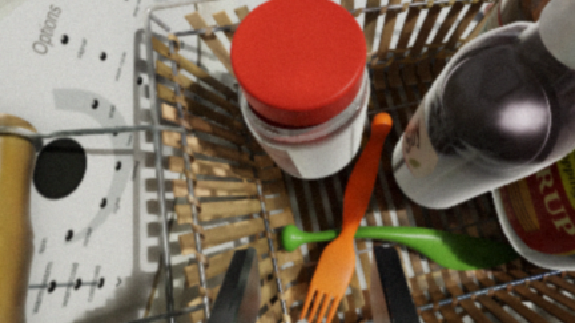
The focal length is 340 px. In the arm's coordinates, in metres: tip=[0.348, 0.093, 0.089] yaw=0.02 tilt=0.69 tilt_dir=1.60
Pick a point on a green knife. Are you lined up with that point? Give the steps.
Green knife: pixel (475, 258)
Going straight down, the gripper lands at: (320, 265)
Error right in the image: about 0.111 m
Error up in the image: about 0.005 m
Image right, in the arm's axes = (cos(yaw), sin(yaw)) = (cos(0.02), sin(0.02)) = (1.000, 0.020)
Image up, in the arm's axes = (-sin(yaw), cos(yaw)) = (-0.020, 1.000)
Move = error right * image right + error up * image up = 0.111 * (1.000, 0.020) + 0.005 * (-0.020, 1.000) = (0.111, 0.007) m
Goal = tip + move = (0.348, 0.093) + (0.111, 0.007) = (0.459, 0.100) m
Length of the move = sqrt(0.111^2 + 0.007^2) = 0.111 m
Lined up (within 0.02 m)? 0.111 >= 0.02, so no
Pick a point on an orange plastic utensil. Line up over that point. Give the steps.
Orange plastic utensil: pixel (333, 273)
Going straight down, the gripper lands at: (320, 265)
Error right in the image: about 0.009 m
Error up in the image: about -0.004 m
Image right, in the arm's axes = (cos(yaw), sin(yaw)) = (cos(0.02), sin(0.02)) = (1.000, 0.020)
Image up, in the arm's axes = (-sin(yaw), cos(yaw)) = (-0.020, 1.000)
Move = error right * image right + error up * image up = 0.009 * (1.000, 0.020) + (-0.004) * (-0.020, 1.000) = (0.009, -0.004) m
Goal = tip + move = (0.348, 0.093) + (0.009, -0.004) = (0.357, 0.089) m
Length of the move = sqrt(0.009^2 + (-0.004)^2) = 0.010 m
Lined up before the move (within 0.02 m)? 0.010 < 0.02, so yes
